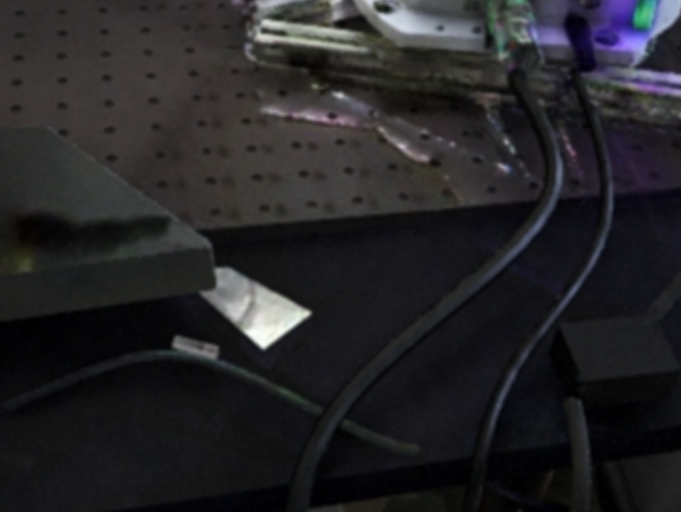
range to the point at (622, 122): 58.3 centimeters
the point at (213, 181) depth estimate: 52.6 centimeters
the thin cable near (476, 483) ↔ the black cable near (537, 124) distance: 19.7 centimeters
spatial distance the point at (213, 181) to the point at (365, 54): 12.7 centimeters
deeper of the thin cable near (476, 483) and the black cable near (537, 124): the black cable
